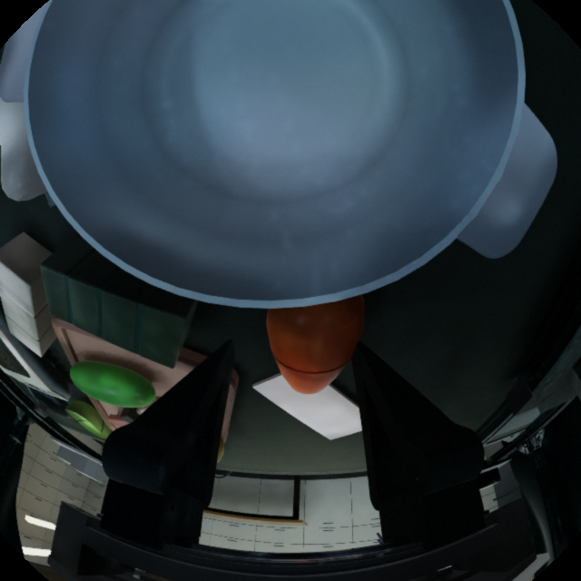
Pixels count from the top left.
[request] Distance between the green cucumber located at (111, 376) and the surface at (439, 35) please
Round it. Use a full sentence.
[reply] The real-world distance between the green cucumber located at (111, 376) and the surface at (439, 35) is approximately 24 centimetres.
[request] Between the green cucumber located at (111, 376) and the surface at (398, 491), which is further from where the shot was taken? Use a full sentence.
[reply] Between the surface at (398, 491) and the green cucumber located at (111, 376), the more distant from the lens is the green cucumber located at (111, 376).
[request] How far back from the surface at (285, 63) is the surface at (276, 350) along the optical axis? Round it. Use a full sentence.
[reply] The depth offset of the surface at (276, 350) relative to the surface at (285, 63) is 4 centimetres.
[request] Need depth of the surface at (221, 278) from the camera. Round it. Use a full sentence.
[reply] The z-distance from the camera to the surface at (221, 278) is 7 centimetres.
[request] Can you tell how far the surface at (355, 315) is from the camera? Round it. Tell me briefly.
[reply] The scene depth at the surface at (355, 315) is 10 centimetres.
